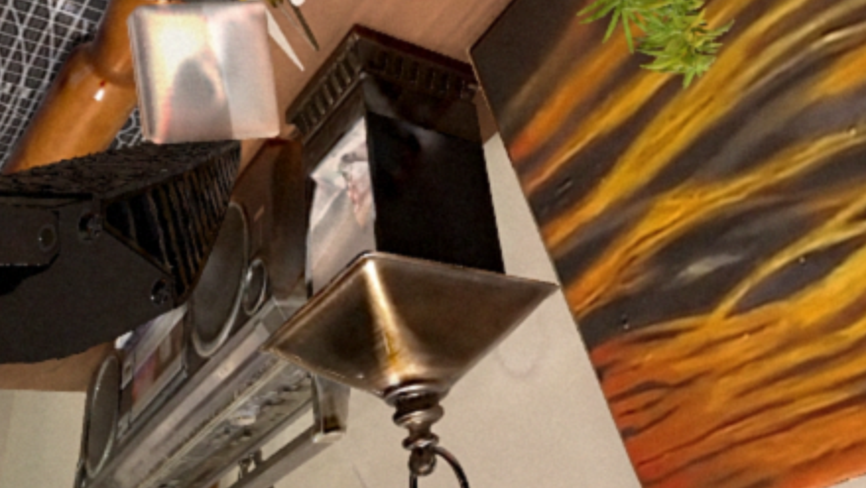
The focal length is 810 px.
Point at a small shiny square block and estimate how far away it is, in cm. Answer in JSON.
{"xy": [176, 48], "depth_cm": 18.0}
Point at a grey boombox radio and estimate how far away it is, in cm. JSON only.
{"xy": [168, 410], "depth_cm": 60.9}
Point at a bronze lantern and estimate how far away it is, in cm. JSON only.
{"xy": [439, 302], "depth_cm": 40.8}
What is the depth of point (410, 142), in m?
0.468
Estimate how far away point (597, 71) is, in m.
0.430
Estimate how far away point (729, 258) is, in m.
0.371
